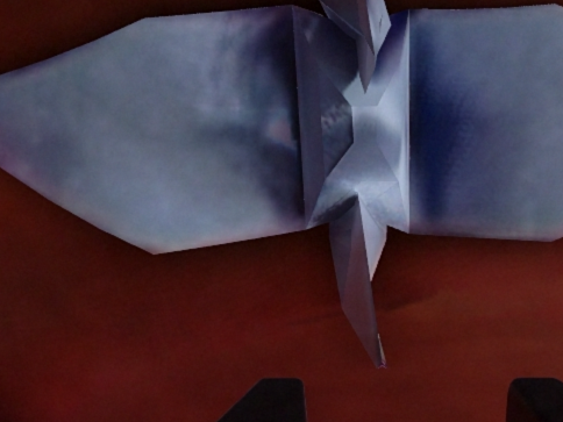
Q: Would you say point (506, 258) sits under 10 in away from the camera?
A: yes
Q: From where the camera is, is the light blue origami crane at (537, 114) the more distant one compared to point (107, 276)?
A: no
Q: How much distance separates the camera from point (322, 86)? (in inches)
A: 6.2 in
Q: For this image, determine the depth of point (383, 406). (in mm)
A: 191 mm
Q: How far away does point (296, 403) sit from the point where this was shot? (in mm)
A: 94 mm
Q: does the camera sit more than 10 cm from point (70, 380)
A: yes
